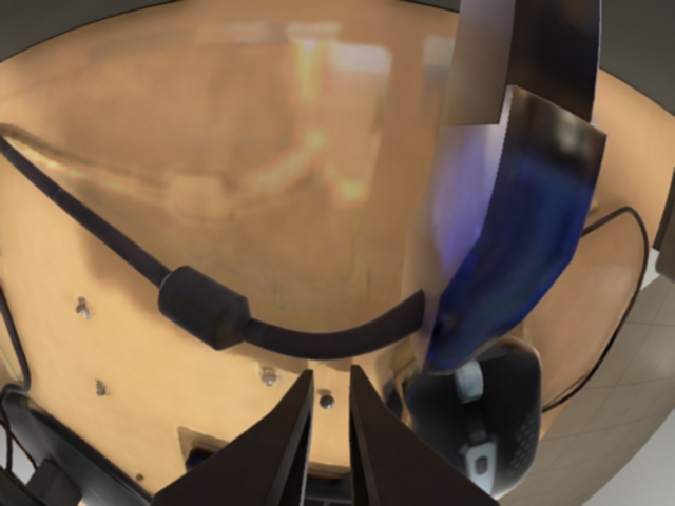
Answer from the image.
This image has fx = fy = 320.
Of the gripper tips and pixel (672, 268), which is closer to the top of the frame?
Pixel (672, 268) is closer to the top edge than the gripper tips.

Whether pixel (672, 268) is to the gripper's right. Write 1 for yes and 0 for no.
1

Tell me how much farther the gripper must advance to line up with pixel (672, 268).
Around 0.10 meters forward.

